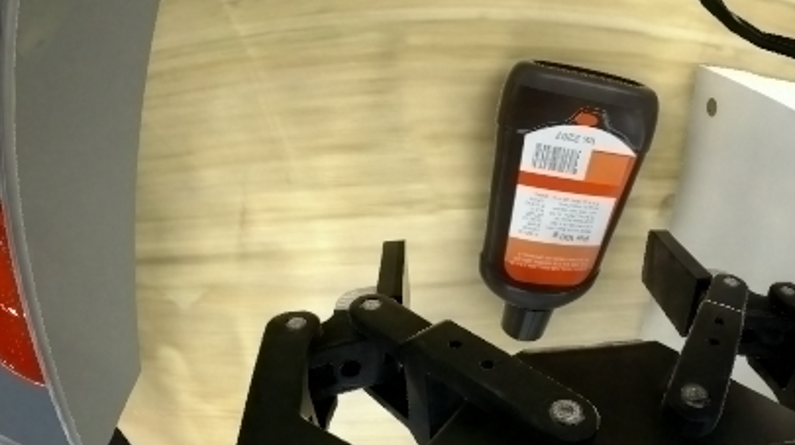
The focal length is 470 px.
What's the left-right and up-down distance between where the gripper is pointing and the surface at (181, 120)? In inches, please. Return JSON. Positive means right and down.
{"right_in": -7, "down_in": -2}
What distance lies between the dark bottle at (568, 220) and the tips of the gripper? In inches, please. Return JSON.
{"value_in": 3}
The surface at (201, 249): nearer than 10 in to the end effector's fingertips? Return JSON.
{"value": true}
